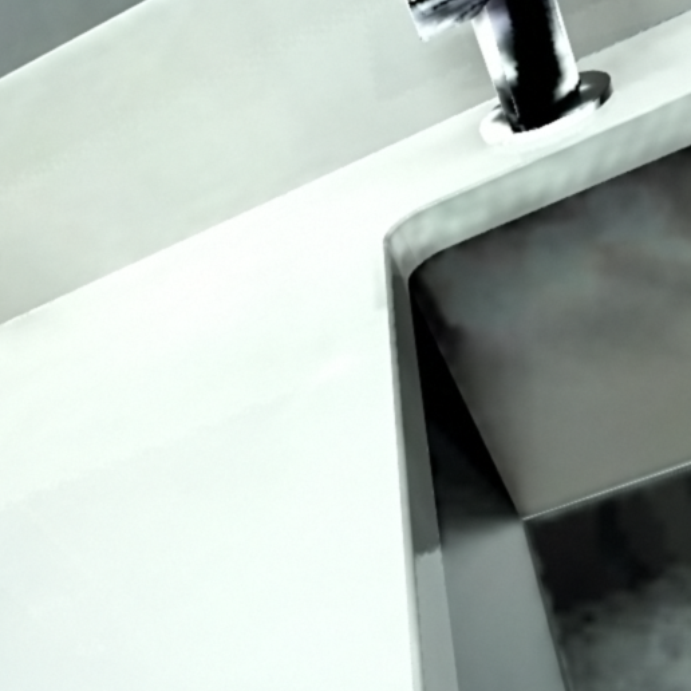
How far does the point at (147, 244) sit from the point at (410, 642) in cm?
About 30.9 cm.

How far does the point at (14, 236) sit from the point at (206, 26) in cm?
About 14.6 cm.

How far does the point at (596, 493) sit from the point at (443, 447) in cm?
About 15.2 cm.

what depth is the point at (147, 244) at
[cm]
Somewhere near 39.8 cm.

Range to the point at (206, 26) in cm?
About 34.6 cm from the camera.

